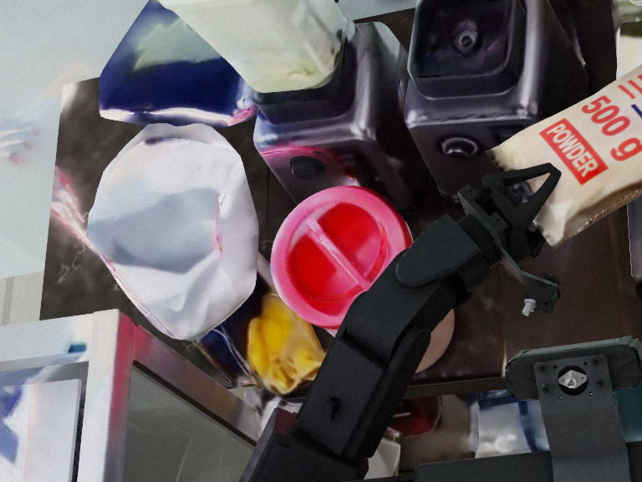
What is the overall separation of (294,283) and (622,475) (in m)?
0.670

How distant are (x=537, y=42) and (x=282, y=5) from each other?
1.077 feet

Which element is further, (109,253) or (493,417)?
(493,417)

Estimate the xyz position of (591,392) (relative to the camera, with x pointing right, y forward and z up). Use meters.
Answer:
(0.184, 0.915, -0.103)

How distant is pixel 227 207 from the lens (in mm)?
1682

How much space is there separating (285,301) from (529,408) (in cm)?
60.8

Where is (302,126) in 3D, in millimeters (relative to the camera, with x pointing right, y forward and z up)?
(-23, 1663, 141)

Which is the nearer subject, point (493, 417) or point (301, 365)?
point (301, 365)

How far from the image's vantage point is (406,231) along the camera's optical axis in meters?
1.515

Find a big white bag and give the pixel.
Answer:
(207, 253)

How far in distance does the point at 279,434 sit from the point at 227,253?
395 millimetres

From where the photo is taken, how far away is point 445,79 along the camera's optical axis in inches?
61.06

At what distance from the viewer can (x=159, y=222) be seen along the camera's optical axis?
1.679 meters

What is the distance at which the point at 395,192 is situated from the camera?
1736 millimetres

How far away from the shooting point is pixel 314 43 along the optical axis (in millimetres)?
1539

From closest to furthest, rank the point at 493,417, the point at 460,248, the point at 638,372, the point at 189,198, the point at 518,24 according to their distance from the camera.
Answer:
the point at 638,372 → the point at 460,248 → the point at 518,24 → the point at 189,198 → the point at 493,417

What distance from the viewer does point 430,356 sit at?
166.5 centimetres

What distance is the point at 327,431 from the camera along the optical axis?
4.351 feet
